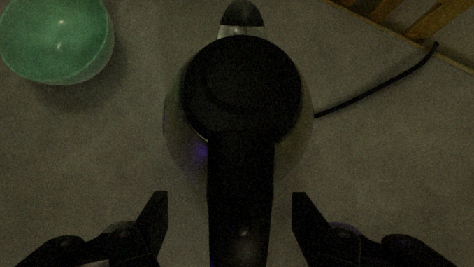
**Question:** How far is the fingertip position from the mint green bowl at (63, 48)?
**Answer:** Roughly 401 mm

**Question:** Does the black power cord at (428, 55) appear on the left or right relative to the tool tip?
**Answer:** Right

**Question:** The point at (375, 230), the point at (228, 12): which is nearer to the fingertips?
**Answer:** The point at (228, 12)

**Question:** how far is the point at (141, 108) away from the gripper tips
**Answer:** Roughly 286 mm

**Question:** Find the depth of the black power cord.
**Answer:** Roughly 392 mm

